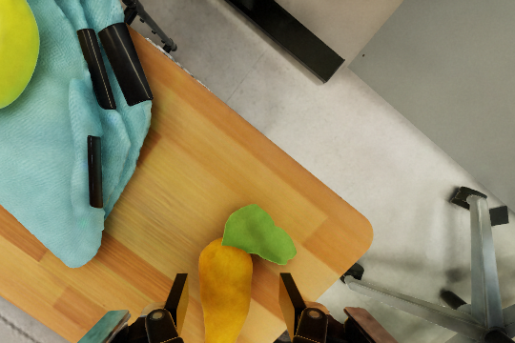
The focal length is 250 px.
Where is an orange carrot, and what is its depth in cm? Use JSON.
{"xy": [257, 233], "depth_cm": 18.1}
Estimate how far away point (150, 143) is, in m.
0.186
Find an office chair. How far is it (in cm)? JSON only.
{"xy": [483, 316], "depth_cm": 63.6}
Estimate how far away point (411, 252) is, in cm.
78.3
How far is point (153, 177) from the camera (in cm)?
19.1
